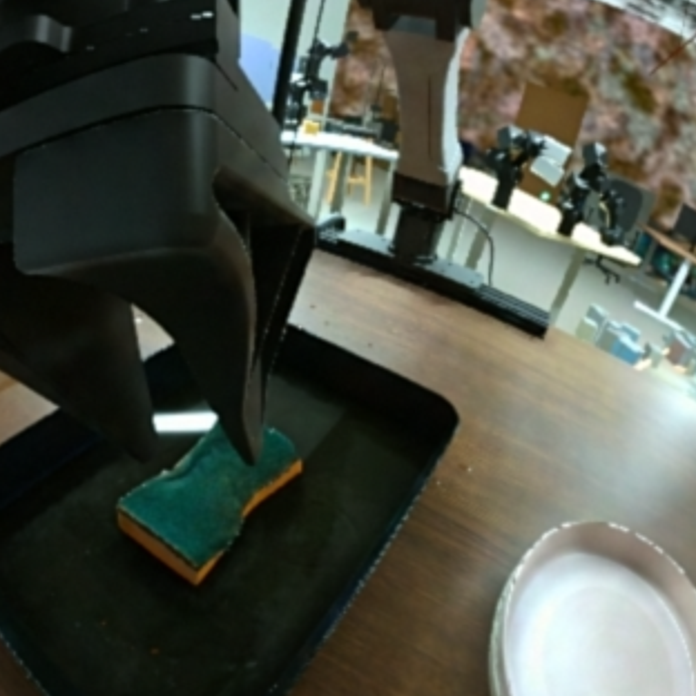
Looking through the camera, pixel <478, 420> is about 338 millimetres away.
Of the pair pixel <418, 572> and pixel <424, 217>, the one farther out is pixel <424, 217>.
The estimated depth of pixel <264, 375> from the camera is 135 millimetres.
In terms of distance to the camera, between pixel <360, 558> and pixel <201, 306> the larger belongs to pixel <360, 558>.
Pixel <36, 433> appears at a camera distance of 185 millimetres.
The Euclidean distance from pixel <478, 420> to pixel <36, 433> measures 315 millimetres.
